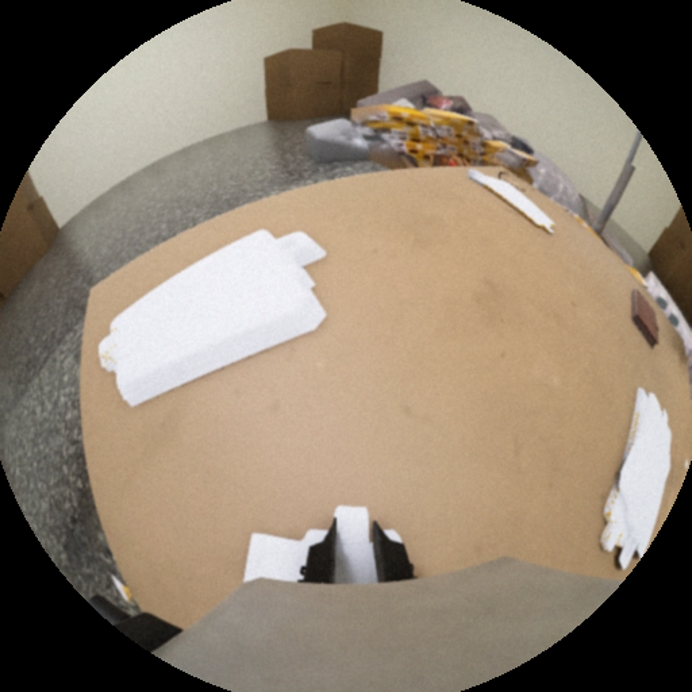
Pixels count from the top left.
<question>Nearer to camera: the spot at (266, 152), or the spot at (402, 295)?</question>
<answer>the spot at (402, 295)</answer>
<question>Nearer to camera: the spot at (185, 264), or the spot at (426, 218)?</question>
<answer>the spot at (185, 264)</answer>
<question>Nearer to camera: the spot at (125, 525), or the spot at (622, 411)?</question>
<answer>the spot at (125, 525)</answer>
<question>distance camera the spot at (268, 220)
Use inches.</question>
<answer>11.4 inches</answer>
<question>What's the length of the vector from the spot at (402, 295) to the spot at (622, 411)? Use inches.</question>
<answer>12.5 inches</answer>
